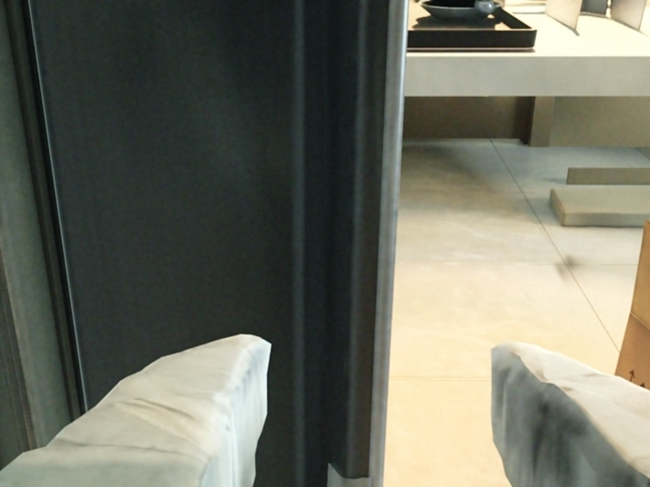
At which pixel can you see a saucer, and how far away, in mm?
(478,11), 873 mm

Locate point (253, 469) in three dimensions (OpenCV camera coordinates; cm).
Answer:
(-0.8, 2.7, 9.1)

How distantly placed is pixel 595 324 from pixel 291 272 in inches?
76.84

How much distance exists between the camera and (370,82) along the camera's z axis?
11.1 centimetres

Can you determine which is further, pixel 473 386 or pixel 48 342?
pixel 473 386

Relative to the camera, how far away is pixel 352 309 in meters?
0.127

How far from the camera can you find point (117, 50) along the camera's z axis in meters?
0.122

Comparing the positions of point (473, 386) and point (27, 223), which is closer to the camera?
point (27, 223)

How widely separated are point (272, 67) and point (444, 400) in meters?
1.605

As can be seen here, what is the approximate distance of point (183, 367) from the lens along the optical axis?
8.6 centimetres

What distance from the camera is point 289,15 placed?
121mm

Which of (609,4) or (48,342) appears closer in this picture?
(48,342)

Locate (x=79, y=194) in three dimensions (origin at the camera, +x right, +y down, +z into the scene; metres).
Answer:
(-0.041, -0.008, 0.131)

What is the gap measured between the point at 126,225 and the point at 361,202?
1.68 inches

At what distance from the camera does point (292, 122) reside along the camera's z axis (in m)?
0.128

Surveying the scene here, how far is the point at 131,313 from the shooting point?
14.1 cm

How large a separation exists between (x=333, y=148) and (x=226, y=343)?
1.55 inches

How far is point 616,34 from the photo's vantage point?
33.84 inches
